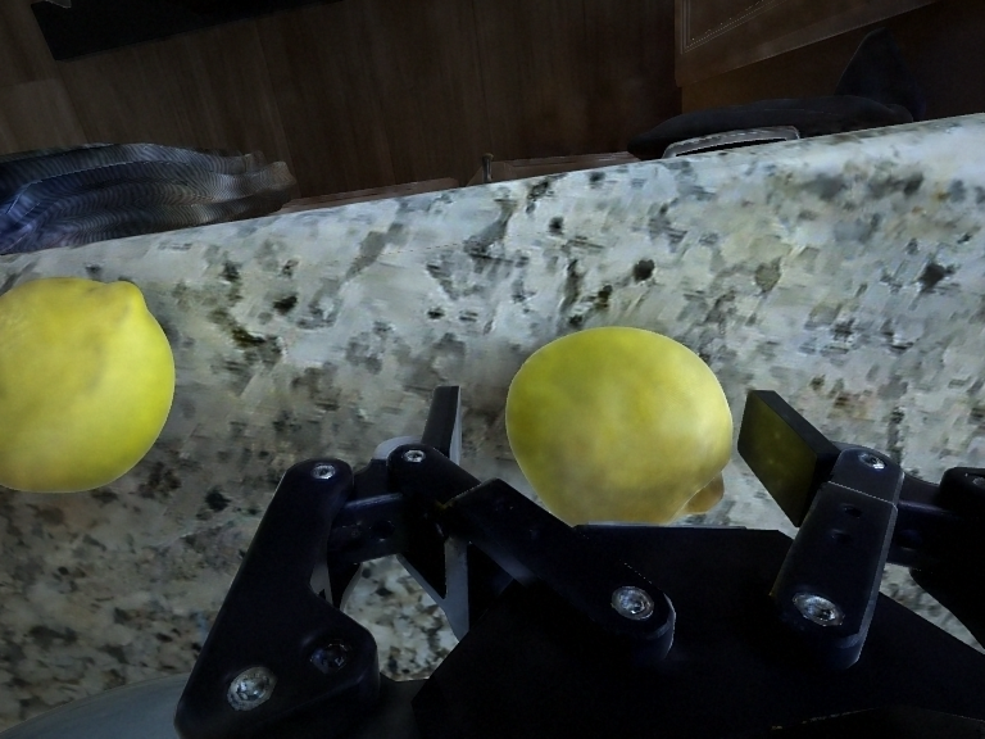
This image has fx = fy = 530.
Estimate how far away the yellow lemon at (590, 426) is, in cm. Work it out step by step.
True span ~ 6.0 cm
Edge pixels: (506, 429), (732, 423)
Span in the image = sqrt((732 - 506)**2 + (429 - 423)**2) = 226 px
Distance = focal length * true span / span in the image = 530 * 6.0 / 226 = 14.1 cm
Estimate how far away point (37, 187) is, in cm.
31.5
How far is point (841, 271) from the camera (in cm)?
17.1
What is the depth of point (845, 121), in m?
0.29
